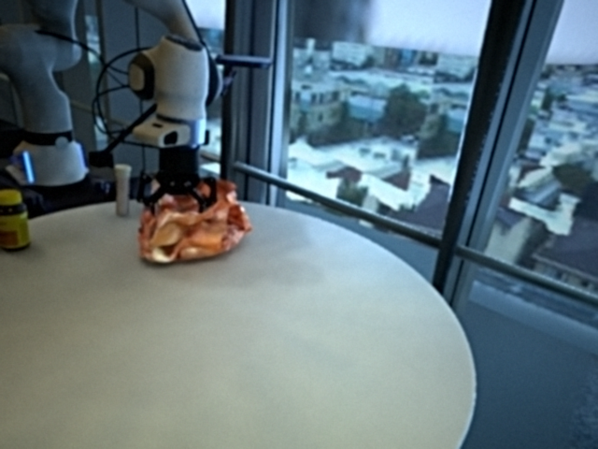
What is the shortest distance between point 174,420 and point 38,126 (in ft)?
3.009

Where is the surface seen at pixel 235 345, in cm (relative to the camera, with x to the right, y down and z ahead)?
(-9.3, 17.9, 64.4)

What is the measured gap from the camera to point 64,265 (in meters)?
0.785

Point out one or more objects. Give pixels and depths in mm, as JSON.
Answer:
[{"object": "small tube", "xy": [123, 196], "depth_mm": 979}]

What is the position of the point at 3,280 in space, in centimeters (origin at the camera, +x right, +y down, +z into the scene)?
(-49.0, 9.2, 72.1)

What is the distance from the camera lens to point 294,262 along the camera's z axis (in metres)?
0.902

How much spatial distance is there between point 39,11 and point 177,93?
1.779ft

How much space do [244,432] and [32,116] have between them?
0.985m

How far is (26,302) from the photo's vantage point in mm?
675

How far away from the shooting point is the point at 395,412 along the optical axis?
0.563 metres

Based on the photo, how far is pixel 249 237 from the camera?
0.984m

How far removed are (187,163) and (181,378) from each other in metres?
0.392

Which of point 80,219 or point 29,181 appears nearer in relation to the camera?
point 80,219

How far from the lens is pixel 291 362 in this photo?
62.5 cm

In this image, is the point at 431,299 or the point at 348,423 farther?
the point at 431,299

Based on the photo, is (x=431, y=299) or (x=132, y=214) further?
(x=132, y=214)

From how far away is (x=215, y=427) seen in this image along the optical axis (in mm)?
509

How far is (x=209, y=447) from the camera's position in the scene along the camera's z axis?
19.04 inches
